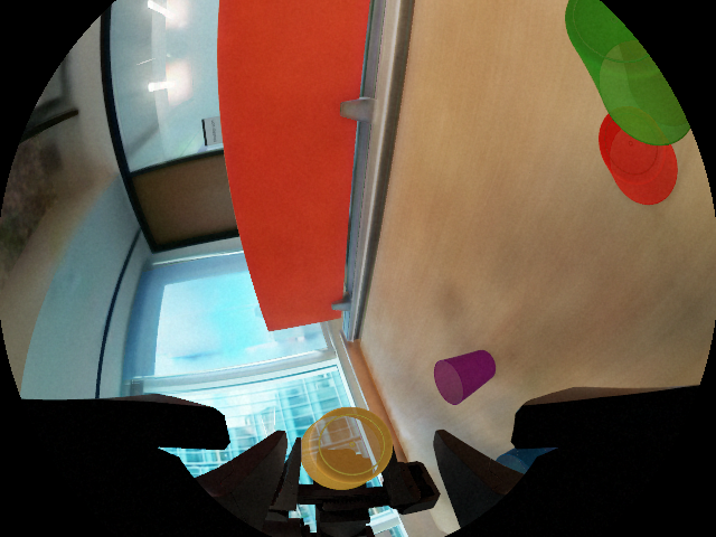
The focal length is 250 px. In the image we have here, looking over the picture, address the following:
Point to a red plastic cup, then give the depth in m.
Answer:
[623,176], 0.087 m

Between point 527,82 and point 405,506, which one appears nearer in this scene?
point 405,506

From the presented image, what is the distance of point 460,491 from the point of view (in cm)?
6.3

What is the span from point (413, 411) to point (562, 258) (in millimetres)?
627

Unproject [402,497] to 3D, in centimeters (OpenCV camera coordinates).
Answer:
(4.0, 20.6, 15.5)

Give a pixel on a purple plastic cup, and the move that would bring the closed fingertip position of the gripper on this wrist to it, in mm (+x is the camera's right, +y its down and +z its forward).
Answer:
(474, 365), offset (172, 61, 224)

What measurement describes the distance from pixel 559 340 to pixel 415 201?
37.3cm

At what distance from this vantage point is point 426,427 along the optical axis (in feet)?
1.912

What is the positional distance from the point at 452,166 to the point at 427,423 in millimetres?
631

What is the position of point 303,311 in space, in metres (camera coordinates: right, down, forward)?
(-0.203, 0.161, 0.907)

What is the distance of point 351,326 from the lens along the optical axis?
3.400 feet

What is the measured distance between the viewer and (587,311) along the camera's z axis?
7.31 inches

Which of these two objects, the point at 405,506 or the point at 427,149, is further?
the point at 427,149

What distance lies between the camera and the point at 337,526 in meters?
0.146

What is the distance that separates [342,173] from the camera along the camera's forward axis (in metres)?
0.592

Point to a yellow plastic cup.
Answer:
(345, 446)

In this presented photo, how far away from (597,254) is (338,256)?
682 mm

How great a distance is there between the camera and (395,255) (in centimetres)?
62.6

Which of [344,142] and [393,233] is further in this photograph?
[393,233]

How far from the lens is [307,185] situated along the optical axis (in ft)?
1.902
